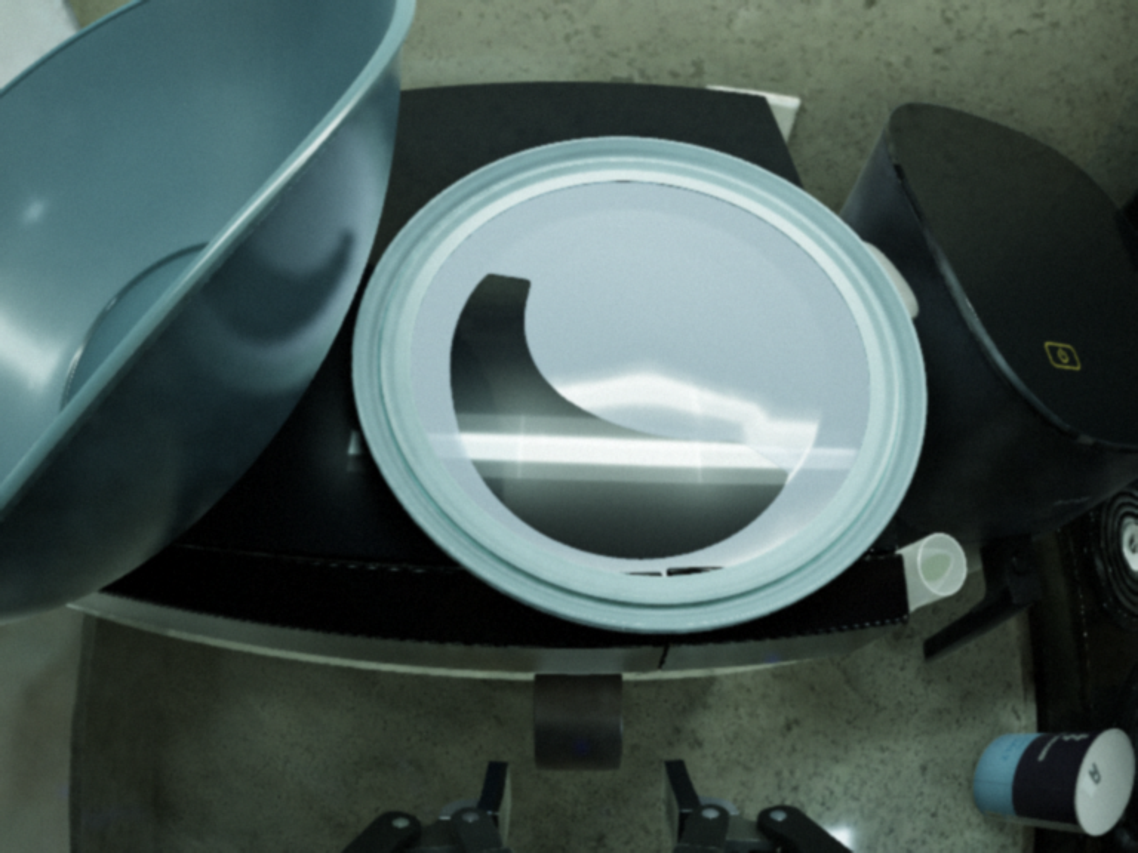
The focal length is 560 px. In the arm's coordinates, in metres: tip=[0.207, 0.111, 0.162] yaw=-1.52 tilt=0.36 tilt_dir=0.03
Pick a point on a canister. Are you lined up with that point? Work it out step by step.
Canister: pixel (1103, 767)
Going straight down, the gripper lands at: (575, 729)
Offset right in the image ~ 0.401 m
Offset up in the image ~ -0.096 m
Image right, in the arm's axes = (cos(yaw), sin(yaw)) = (cos(-1.52), sin(-1.52)) = (0.051, -0.999)
Image up, in the arm's axes = (-sin(yaw), cos(yaw)) = (0.999, 0.051)
Move = offset right * image right + offset up * image up = 0.401 * (0.051, -0.999) + (-0.096) * (0.999, 0.051) = (-0.075, -0.405) m
Goal = tip + move = (0.207, 0.111) + (-0.075, -0.405) = (0.132, -0.294) m
Length of the move = sqrt((-0.075)**2 + (-0.405)**2) = 0.412 m
Lined up (within 0.02 m)? 0.412 >= 0.02, so no
